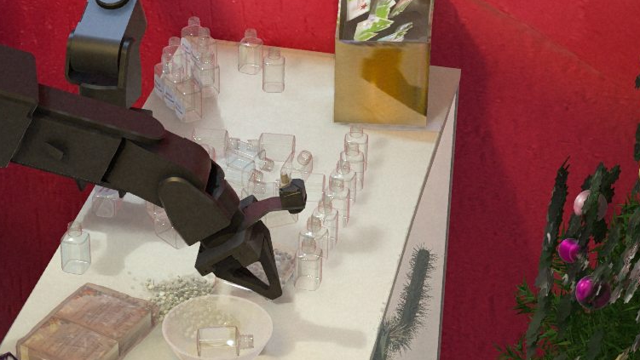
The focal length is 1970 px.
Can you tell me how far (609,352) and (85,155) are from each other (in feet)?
2.720

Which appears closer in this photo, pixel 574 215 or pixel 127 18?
pixel 127 18

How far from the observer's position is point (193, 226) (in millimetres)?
2088

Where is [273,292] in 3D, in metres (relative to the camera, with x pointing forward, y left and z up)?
(2.164, 0.051, -0.124)

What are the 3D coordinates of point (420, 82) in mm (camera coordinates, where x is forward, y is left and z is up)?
(2496, -128, 123)

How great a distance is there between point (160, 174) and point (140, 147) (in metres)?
0.038

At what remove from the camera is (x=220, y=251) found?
6.875 feet

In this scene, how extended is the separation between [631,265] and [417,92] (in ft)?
1.161

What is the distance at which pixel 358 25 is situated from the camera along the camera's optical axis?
257.2 centimetres

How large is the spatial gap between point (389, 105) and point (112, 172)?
544 mm

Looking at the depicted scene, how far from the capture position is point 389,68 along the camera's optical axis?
2.486m

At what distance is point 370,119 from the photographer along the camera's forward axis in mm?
2528

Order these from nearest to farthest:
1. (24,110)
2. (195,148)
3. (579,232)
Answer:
(24,110), (195,148), (579,232)

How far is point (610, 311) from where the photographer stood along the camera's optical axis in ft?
8.198

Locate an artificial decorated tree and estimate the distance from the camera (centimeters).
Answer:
(631, 347), 248.9 centimeters

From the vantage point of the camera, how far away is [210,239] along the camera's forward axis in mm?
2107

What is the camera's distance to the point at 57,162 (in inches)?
80.48

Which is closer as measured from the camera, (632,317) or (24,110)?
(24,110)
